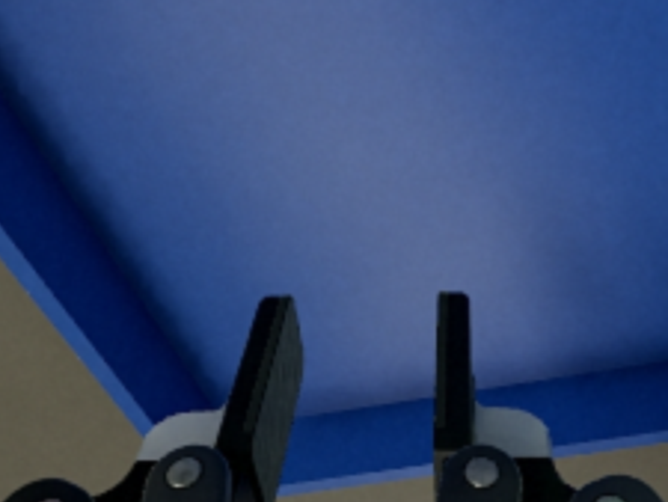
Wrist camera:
the spot at (494, 117) distance from viewpoint: 238 mm.
the spot at (577, 206) camera distance: 257 mm.
the spot at (473, 126) distance from viewpoint: 241 mm.
camera-to-spot at (538, 372) distance: 316 mm.
dist the spot at (170, 209) to the spot at (538, 372): 167 mm.
the spot at (209, 16) z-depth: 230 mm.
depth to the spot at (170, 209): 281 mm.
